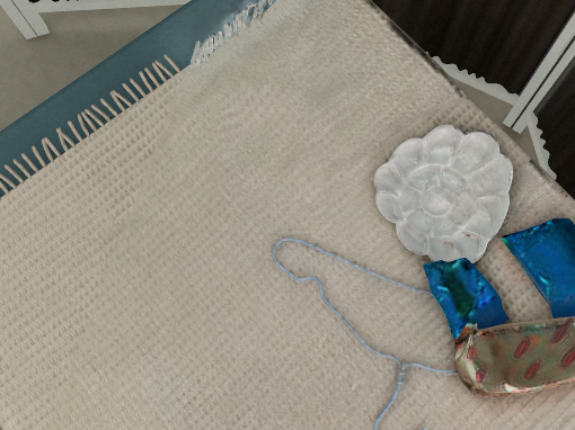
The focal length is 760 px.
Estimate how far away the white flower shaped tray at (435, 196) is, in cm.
98.6
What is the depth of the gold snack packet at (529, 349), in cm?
89.0
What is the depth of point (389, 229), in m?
0.940
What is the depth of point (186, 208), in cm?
94.2
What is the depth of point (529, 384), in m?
0.855
